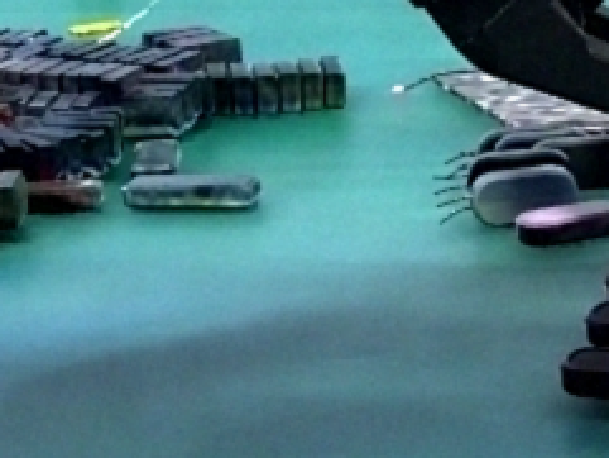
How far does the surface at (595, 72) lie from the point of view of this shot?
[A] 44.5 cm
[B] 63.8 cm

[B] 63.8 cm

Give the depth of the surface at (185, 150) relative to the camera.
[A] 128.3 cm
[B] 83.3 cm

[B] 83.3 cm

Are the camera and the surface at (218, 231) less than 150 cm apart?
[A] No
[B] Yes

[B] Yes

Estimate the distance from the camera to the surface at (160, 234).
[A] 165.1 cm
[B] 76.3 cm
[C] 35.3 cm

[B] 76.3 cm

